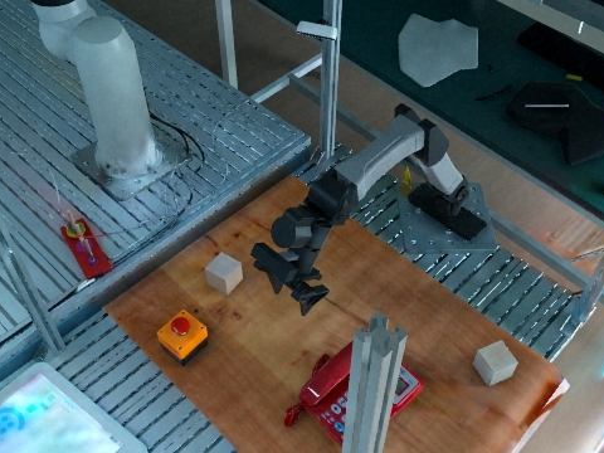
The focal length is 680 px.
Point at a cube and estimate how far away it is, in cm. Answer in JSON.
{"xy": [217, 272], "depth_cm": 153.3}
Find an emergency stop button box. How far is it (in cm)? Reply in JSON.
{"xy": [188, 344], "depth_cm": 140.9}
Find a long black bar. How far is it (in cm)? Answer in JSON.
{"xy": [597, 66], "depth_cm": 209.4}
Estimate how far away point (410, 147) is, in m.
1.30
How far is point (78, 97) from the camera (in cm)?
192.8
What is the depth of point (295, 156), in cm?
180.5
